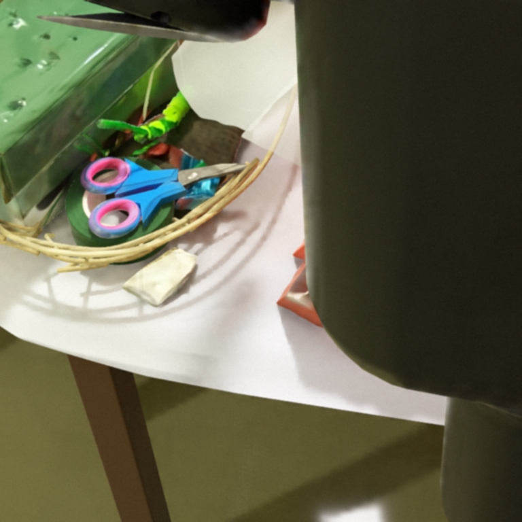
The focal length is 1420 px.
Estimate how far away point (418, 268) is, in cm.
41.5
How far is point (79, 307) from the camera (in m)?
1.041
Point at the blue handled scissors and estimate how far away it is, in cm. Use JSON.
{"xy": [142, 185], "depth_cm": 105.4}
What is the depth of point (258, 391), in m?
0.998
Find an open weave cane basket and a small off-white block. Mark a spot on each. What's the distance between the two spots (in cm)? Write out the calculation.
Open weave cane basket: pixel (95, 256), depth ≈ 101.3 cm
Small off-white block: pixel (165, 268), depth ≈ 103.9 cm
Difference across the image ≈ 5.1 cm
Depth difference = 103.9 - 101.3 = 2.6 cm
Distance = √(difference across the image² + depth difference²) = √(5.1² + 2.6²) = 5.7 cm
